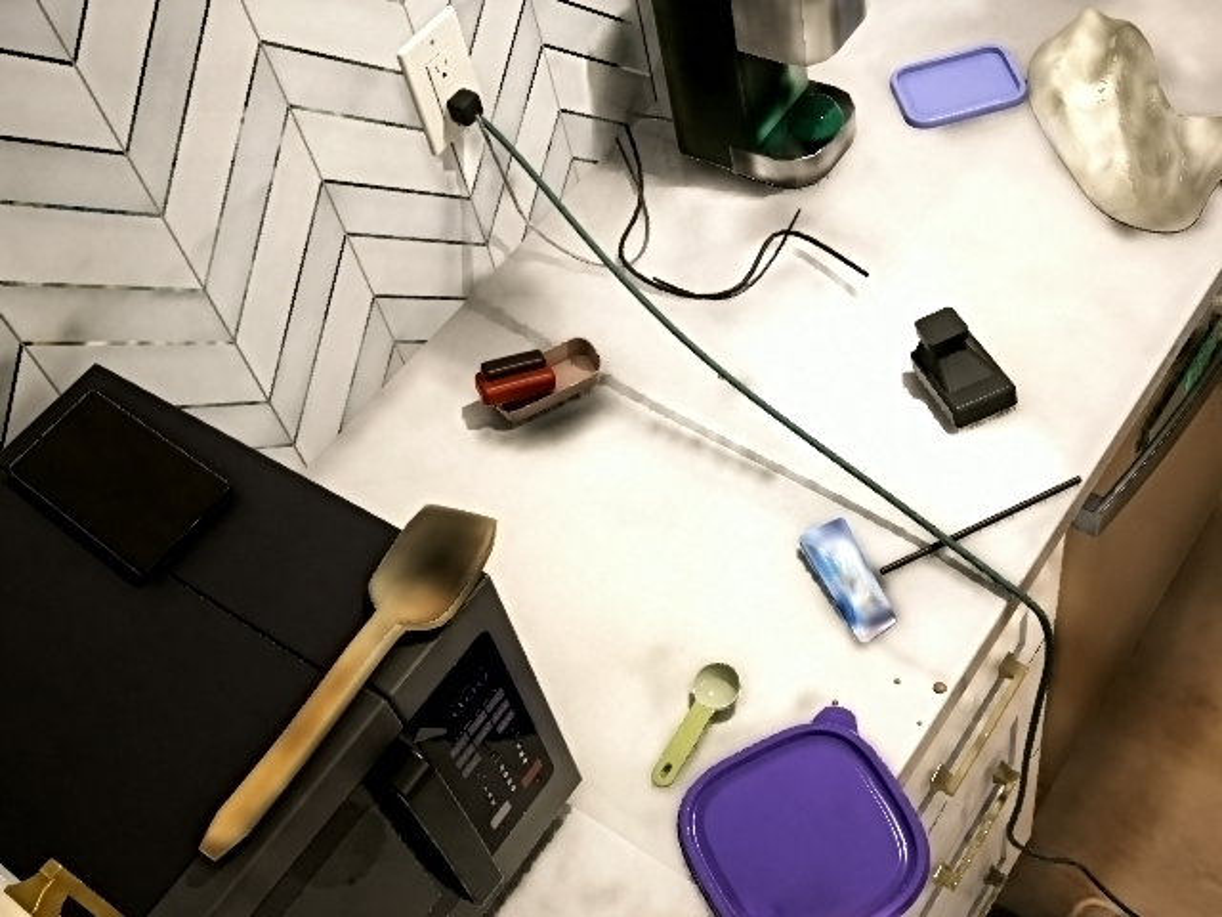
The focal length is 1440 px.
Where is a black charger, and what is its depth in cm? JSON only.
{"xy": [976, 379], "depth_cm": 132.3}
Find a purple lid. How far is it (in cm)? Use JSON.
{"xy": [778, 814], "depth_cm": 113.0}
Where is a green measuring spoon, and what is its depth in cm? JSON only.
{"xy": [720, 679], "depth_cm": 121.0}
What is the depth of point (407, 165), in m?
1.395
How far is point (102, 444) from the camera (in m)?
1.043
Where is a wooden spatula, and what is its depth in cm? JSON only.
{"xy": [430, 587], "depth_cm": 90.5}
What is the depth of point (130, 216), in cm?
115.6
